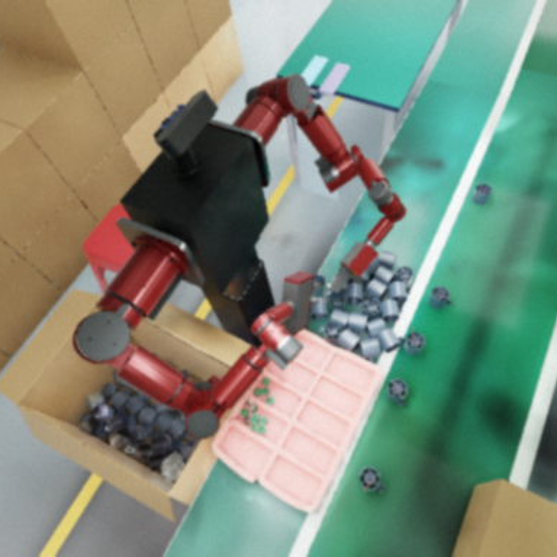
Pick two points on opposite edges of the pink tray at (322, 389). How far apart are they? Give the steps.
Physical span ≈ 42.7 cm
Edges: (260, 484), (333, 345)
Span in pixels = sqrt((333 - 260)^2 + (484 - 345)^2) = 157 px
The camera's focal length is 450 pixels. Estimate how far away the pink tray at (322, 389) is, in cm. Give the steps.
Distance = focal length * physical span / span in pixels = 450 * 42.7 / 157 = 122.4 cm
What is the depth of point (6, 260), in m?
1.982
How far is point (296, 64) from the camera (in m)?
2.025
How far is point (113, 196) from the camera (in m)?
2.442
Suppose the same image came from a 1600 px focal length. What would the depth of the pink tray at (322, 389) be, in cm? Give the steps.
Distance = focal length * physical span / span in pixels = 1600 * 42.7 / 157 = 435.2 cm
